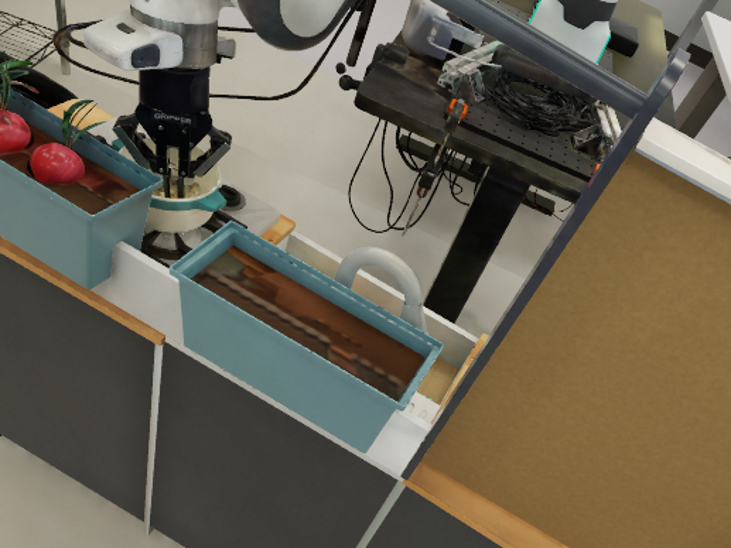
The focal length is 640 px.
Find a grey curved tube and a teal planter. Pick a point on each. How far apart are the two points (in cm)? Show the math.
Grey curved tube: at (371, 254), depth ≈ 64.9 cm
Teal planter: at (323, 341), depth ≈ 64.1 cm
Offset across the image ≈ 9.9 cm
Depth offset = 64.9 - 64.1 = 0.8 cm
Distance = √(offset across the image² + depth offset²) = √(9.9² + 0.8²) = 9.9 cm
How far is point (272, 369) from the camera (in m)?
0.650
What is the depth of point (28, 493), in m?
1.130
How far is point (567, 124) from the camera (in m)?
1.103
